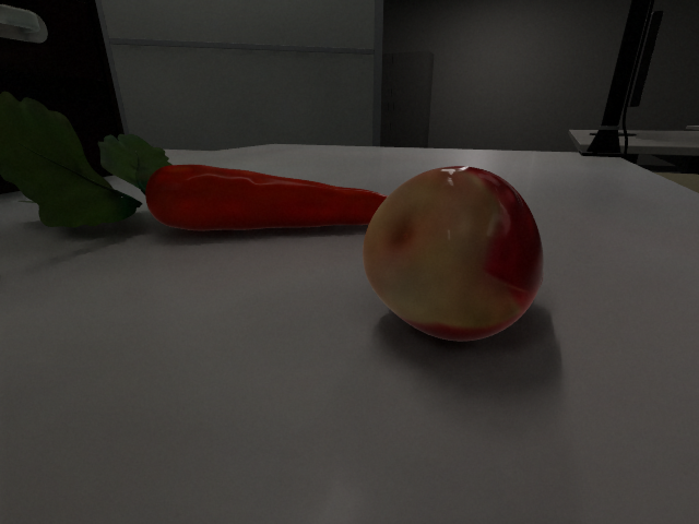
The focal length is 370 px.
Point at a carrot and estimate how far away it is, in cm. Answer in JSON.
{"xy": [209, 195], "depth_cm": 23.0}
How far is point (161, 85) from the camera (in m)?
1.256
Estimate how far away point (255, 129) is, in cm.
138.7
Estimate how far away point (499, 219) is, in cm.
10.2
